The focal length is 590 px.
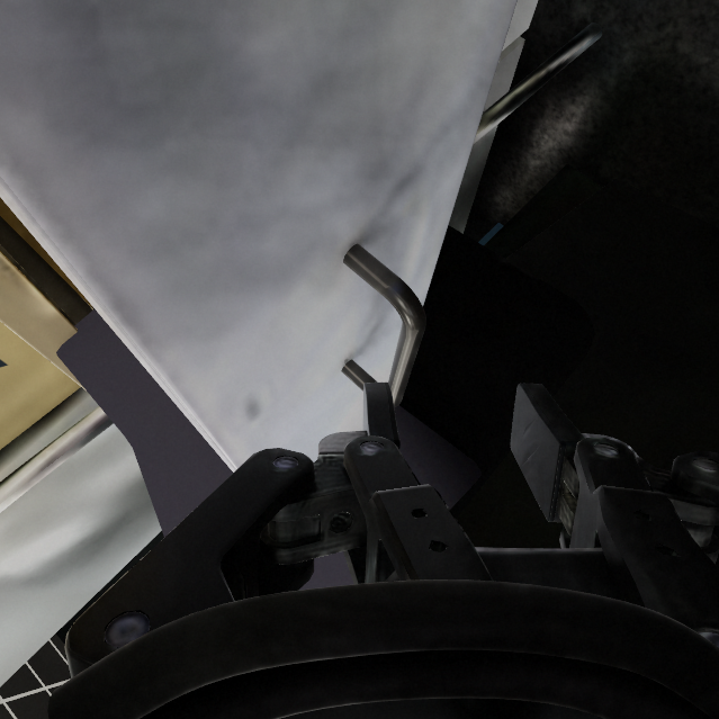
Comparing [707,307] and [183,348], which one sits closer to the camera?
[183,348]

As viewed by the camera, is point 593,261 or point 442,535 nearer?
point 442,535

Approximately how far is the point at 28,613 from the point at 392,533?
1.164 metres

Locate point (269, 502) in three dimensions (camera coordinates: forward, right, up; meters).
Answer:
(0.107, -0.017, -0.026)

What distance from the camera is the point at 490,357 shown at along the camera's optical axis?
596 mm

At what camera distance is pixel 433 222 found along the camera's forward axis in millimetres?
248

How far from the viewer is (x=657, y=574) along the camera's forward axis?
8.5 centimetres

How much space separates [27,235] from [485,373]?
0.514 meters

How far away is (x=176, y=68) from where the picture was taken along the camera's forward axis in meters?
0.090

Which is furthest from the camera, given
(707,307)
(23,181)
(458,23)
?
(707,307)

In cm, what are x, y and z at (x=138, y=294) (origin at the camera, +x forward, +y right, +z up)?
(12.2, -4.6, 1.4)

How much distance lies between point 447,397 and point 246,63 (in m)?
0.494

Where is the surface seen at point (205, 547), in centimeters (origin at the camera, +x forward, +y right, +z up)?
(9.4, -2.5, -3.0)

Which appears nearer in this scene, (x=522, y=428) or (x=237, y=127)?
(x=237, y=127)

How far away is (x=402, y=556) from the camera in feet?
0.286

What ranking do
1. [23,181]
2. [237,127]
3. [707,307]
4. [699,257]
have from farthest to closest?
1. [699,257]
2. [707,307]
3. [237,127]
4. [23,181]

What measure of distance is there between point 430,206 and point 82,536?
95.0cm

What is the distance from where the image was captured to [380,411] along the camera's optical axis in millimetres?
147

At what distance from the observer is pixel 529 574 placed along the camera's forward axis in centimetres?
9.3

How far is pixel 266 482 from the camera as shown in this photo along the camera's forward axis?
112 millimetres

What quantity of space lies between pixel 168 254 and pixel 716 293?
3.131ft

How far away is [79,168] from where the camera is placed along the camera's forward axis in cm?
8.9

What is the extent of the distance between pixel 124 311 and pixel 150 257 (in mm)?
14
